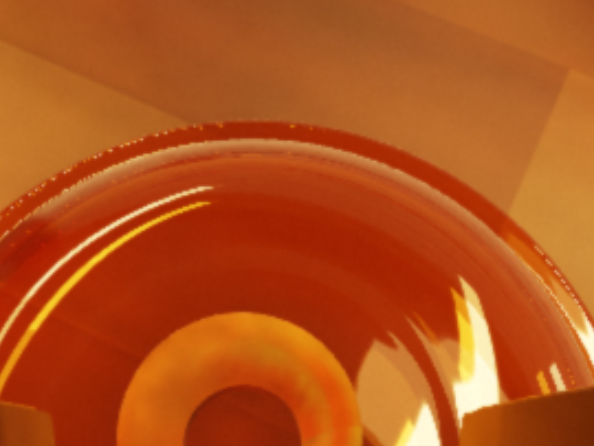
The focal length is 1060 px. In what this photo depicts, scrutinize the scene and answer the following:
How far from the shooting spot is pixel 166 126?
139 mm

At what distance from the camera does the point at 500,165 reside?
13.7 cm

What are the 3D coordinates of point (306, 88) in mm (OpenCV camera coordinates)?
(1, -18, 141)

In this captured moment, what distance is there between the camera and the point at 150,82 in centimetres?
14.2

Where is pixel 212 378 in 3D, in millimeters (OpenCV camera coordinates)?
(-8, 15, 106)

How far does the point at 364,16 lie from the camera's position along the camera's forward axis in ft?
0.48

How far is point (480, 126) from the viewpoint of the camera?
5.49 inches

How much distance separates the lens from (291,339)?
0.10 meters

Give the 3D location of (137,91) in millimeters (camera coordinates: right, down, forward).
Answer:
(-21, -18, 141)

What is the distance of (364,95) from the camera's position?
141 mm

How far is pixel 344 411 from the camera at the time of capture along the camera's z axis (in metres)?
0.10

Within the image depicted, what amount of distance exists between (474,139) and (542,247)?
0.66 inches

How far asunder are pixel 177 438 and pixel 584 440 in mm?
51

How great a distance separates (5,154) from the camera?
0.451 feet
